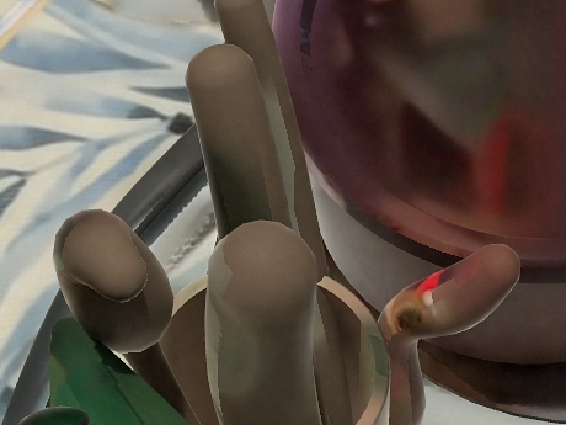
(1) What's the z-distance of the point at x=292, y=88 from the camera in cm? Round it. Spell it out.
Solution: one hundred three centimetres
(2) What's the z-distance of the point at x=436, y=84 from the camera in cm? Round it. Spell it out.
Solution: one hundred four centimetres
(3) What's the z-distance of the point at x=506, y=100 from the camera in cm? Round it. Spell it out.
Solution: one hundred four centimetres
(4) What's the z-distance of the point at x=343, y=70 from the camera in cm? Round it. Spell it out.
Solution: one hundred four centimetres
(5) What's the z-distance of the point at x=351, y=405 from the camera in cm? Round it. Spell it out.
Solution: one hundred one centimetres
